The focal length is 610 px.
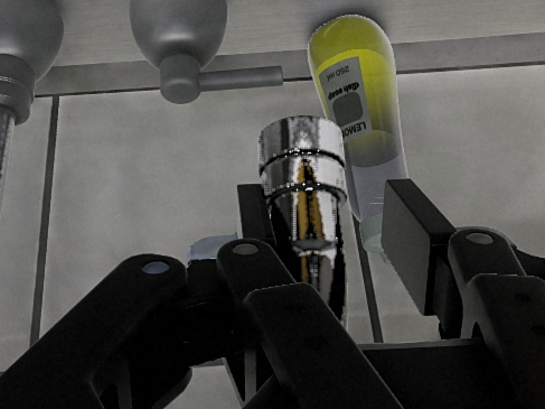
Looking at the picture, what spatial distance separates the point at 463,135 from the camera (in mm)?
432

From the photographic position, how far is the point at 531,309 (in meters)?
0.097

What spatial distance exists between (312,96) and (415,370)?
364mm

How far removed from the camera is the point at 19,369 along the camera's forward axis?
89 mm

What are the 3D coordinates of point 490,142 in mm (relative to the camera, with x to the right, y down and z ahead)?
(150, -42, 429)

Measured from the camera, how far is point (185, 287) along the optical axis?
0.384ft

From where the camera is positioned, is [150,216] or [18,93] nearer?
[18,93]

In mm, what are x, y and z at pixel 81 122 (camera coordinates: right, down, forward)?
(-136, -58, 428)

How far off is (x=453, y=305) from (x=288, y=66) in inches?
13.07

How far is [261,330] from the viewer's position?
9.6 cm

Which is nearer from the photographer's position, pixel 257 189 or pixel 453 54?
pixel 257 189

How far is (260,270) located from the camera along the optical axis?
0.116m

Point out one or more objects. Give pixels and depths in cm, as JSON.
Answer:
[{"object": "faucet handle", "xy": [190, 84], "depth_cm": 33.7}]

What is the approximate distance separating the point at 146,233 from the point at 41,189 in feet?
0.260

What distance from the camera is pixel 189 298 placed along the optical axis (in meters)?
0.117

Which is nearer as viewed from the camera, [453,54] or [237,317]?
[237,317]

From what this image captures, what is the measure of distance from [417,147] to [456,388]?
35.0 centimetres

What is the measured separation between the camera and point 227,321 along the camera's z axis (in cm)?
12.2
